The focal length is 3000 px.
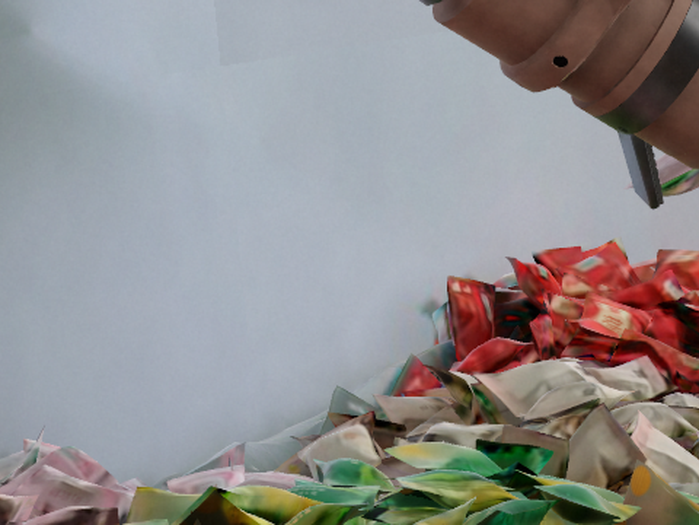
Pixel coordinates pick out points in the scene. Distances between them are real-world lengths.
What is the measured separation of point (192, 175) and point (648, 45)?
34.41 inches

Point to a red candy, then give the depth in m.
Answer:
(498, 358), 1.908 m

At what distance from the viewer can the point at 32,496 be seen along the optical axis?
1534 millimetres

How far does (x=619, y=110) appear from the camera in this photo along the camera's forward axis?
103.5 cm

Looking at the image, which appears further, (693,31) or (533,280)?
(533,280)

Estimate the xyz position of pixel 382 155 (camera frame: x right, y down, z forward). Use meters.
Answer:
(0.022, -0.072, 2.017)

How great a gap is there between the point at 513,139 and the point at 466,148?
5.6 centimetres

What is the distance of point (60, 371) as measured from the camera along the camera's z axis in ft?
5.836

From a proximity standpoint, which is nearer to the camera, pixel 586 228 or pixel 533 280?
pixel 533 280

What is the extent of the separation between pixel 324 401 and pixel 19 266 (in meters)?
0.293

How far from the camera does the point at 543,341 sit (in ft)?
6.331

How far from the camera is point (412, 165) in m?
2.043

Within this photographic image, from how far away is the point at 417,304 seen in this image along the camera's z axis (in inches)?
80.57

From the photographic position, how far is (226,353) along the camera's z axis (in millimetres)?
1894

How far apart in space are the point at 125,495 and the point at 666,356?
427 mm

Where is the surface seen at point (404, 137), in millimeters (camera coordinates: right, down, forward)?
(37, -84, 2035)

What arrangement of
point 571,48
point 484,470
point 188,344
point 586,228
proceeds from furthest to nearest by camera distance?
1. point 586,228
2. point 188,344
3. point 484,470
4. point 571,48

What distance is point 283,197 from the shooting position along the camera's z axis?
6.355ft
